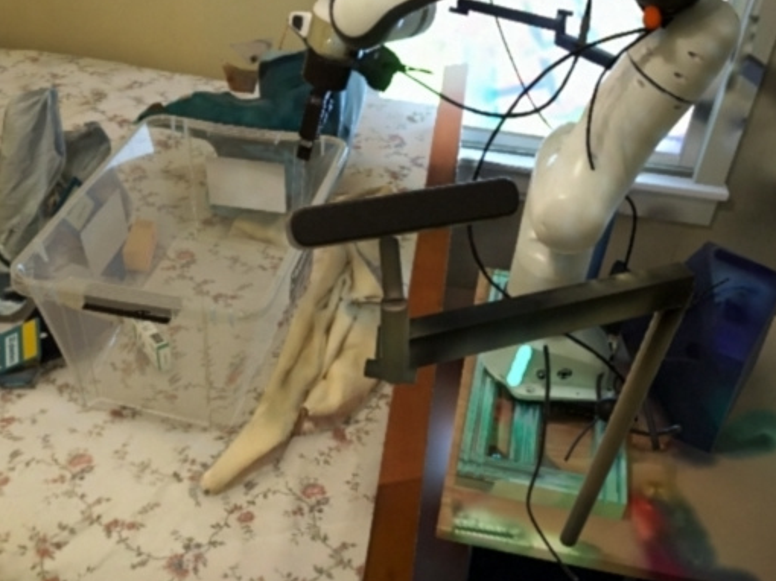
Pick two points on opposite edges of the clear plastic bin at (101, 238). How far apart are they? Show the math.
True span ≈ 40.3 cm
Edge pixels: (50, 221), (298, 298)
Apparent span = √((298 - 50)² + (298 - 221)²) = 260 px
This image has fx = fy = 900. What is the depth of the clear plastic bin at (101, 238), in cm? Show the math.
Distance from the camera = focal length · true span / apparent span = 900 · 40.3 / 260 = 139.5 cm
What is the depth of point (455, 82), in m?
2.155
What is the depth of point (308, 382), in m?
1.457
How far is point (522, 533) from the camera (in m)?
1.272
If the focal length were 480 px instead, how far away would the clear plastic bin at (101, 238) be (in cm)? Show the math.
Distance from the camera = focal length · true span / apparent span = 480 · 40.3 / 260 = 74.4 cm
